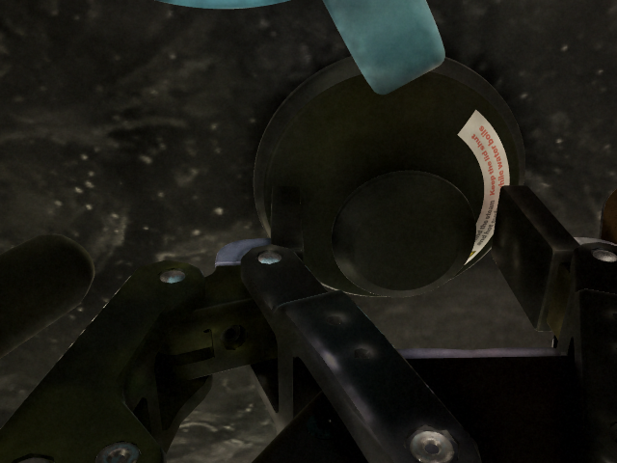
sensor-to-spot at pixel (x=350, y=91) distance ... 16.8cm.
sensor-to-spot at pixel (x=251, y=287) distance ... 11.7cm.
sensor-to-spot at pixel (x=501, y=407) distance ... 9.0cm.
sensor-to-spot at pixel (x=227, y=308) distance ... 11.8cm.
sensor-to-spot at pixel (x=347, y=152) distance ... 17.4cm.
